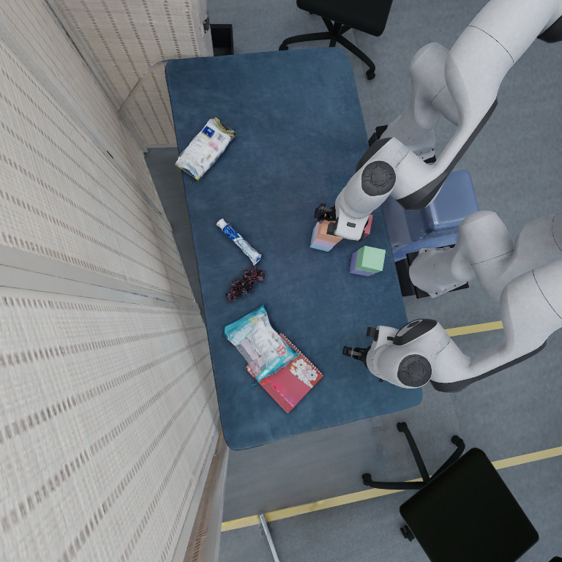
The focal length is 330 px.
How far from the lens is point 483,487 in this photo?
56.24 inches

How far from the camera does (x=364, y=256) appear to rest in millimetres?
1075

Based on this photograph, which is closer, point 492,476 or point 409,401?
point 409,401

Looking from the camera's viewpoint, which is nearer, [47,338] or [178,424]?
[47,338]

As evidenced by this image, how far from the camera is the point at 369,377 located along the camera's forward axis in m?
1.173

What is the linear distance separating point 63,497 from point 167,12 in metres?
1.349

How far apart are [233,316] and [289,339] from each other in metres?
0.213

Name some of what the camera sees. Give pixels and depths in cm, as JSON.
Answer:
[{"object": "office chair", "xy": [476, 511], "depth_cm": 141.5}, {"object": "green cube", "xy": [364, 260], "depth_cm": 107.2}, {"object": "red spiral notebook", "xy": [298, 380], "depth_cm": 113.9}]

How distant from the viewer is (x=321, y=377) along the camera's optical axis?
114.6 centimetres

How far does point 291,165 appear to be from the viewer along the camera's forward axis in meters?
1.230

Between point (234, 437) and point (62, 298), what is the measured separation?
0.817 metres

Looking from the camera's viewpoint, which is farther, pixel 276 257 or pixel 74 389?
pixel 276 257

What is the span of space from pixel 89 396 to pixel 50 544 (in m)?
0.179

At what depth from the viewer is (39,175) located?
0.545m

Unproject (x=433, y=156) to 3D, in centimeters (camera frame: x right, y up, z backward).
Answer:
(58.7, 47.7, -127.7)

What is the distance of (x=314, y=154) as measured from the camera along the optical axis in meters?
1.243

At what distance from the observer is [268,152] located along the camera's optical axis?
1.227m

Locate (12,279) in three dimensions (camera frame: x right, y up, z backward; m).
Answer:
(-0.309, 0.001, -0.383)
